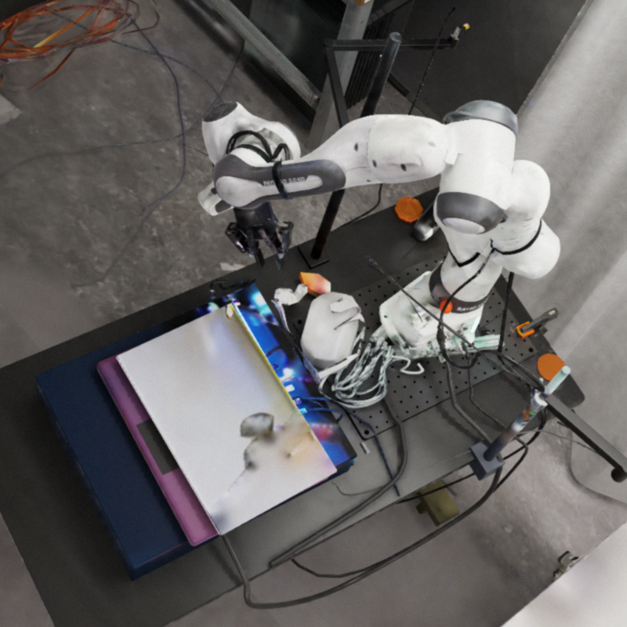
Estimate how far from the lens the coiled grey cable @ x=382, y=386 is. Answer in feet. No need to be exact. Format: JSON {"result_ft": 8}
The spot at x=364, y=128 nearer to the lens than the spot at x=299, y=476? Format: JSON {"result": true}
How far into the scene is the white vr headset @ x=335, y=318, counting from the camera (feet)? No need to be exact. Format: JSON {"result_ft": 8}
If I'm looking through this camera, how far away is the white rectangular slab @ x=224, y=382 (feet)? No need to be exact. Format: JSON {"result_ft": 7}
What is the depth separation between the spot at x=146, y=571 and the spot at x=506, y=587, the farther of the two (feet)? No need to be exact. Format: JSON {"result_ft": 3}
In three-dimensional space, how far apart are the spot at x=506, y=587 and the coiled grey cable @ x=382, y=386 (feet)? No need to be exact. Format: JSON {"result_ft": 3}
